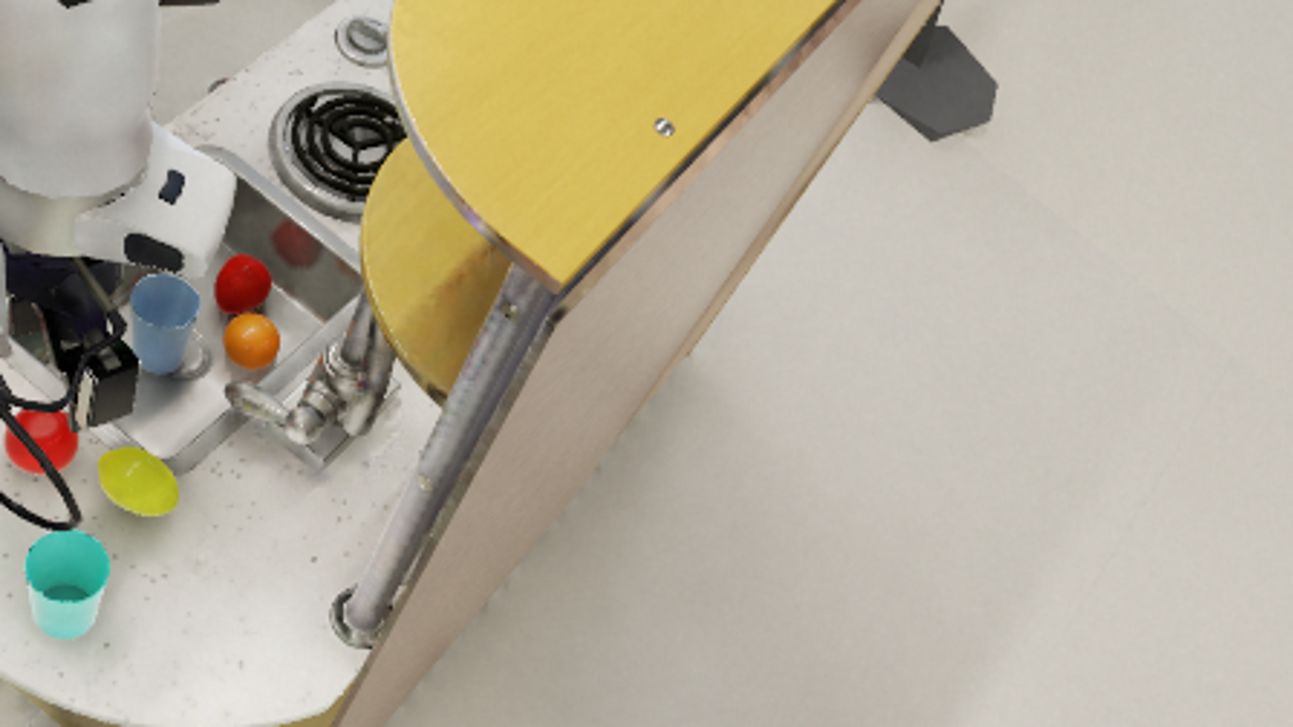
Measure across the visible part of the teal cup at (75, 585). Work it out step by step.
Actual span ≈ 4.7 cm
Opposite edges: (29, 585), (106, 585)
Span in pixels = 106 - 29 = 77 px
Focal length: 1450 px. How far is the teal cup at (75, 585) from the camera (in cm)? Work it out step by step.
Distance = focal length * actual span / span in pixels = 1450 * 4.7 / 77 = 88.5 cm
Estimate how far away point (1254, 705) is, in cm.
190.3
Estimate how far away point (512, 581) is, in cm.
167.1
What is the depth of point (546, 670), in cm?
163.3
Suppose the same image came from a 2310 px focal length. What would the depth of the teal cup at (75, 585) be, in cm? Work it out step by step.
Distance = focal length * actual span / span in pixels = 2310 * 4.7 / 77 = 141.0 cm
